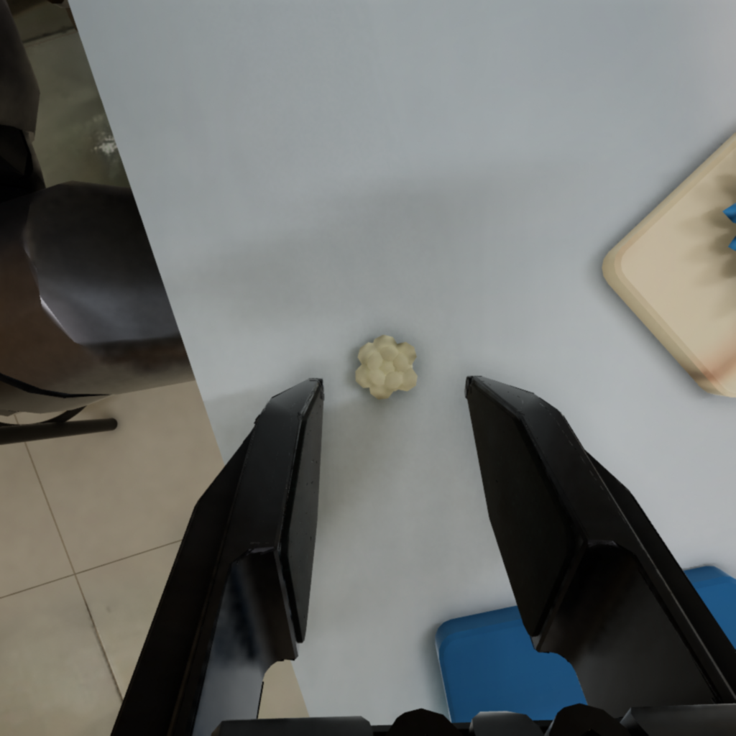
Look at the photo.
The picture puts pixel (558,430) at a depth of 7.1 cm.
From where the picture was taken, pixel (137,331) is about 18.2 cm away.
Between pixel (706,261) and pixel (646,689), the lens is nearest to pixel (646,689).
